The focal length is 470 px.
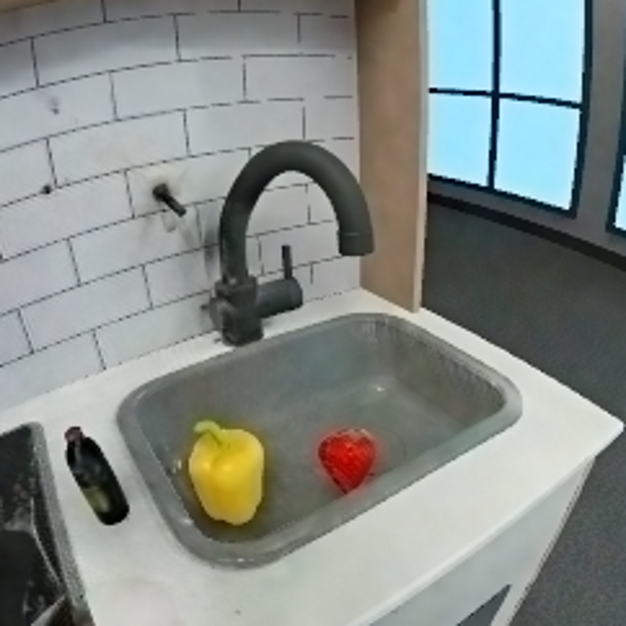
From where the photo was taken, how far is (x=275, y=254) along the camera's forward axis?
16.04 inches

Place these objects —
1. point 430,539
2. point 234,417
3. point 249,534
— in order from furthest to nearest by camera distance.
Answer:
point 234,417 → point 249,534 → point 430,539

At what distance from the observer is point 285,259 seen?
1.239 feet

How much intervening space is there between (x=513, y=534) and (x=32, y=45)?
1.428 ft

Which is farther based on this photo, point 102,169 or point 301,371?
point 301,371

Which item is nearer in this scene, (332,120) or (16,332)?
(16,332)

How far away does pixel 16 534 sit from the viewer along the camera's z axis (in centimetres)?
19.5

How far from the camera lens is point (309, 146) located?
280 mm

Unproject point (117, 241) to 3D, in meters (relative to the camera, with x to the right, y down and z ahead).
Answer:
(-0.141, -0.058, 0.328)

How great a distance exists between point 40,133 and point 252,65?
0.16 metres

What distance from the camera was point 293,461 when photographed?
34.1 cm

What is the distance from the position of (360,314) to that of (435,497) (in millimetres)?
207

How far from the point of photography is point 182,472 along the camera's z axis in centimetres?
33.0

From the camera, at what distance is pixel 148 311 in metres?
0.36

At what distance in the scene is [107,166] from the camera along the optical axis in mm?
306

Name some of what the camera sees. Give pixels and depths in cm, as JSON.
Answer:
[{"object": "yellow bell pepper", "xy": [215, 466], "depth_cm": 26.5}, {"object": "red strawberry", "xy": [347, 459], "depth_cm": 30.0}, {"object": "dark bottle", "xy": [94, 487], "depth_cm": 19.3}]

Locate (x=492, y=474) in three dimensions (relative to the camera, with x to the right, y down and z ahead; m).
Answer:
(0.098, 0.083, 0.232)

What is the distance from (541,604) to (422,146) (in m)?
0.91
